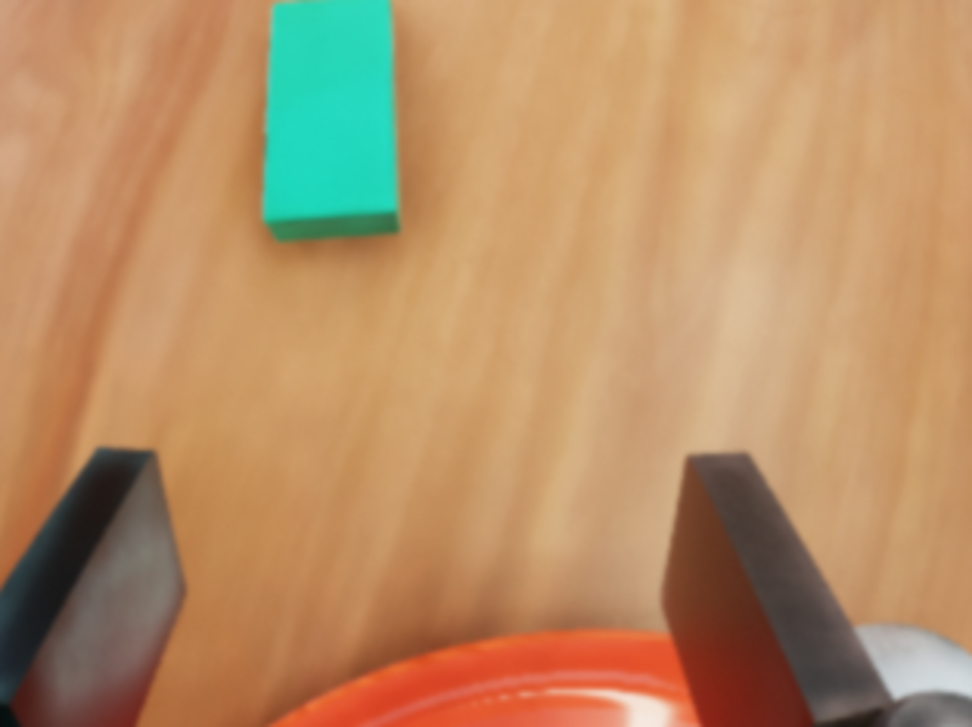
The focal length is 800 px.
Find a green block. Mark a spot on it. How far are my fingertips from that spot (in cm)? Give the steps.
Where the fingertips would meet: at (421, 504), depth ≈ 8.8 cm
Green block: at (340, 144), depth ≈ 17.2 cm
Forward = object depth - fingertip depth = 17.2 - 8.8 = 8.4 cm
Right of the fingertips ≈ -2.2 cm
Down from the fingertips ≈ -5.8 cm
Total distance = √(forward² + right² + down²) = √(8.4² + (-2.2)² + (-5.8)²) = 10.4 cm
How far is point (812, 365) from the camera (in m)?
0.17
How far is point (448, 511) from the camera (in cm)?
16.5
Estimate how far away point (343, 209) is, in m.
0.17
